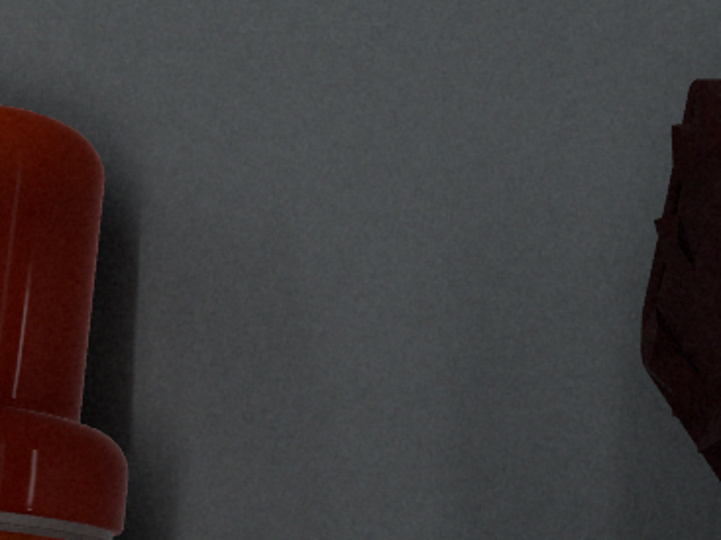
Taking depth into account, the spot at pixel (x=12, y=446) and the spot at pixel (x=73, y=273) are 1.6 centimetres apart.
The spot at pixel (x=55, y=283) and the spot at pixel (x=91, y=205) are 0.8 centimetres apart.
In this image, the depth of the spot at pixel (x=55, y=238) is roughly 10.1 centimetres.
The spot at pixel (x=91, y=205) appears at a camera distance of 10.6 centimetres.
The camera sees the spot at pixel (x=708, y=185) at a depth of 7.2 centimetres.
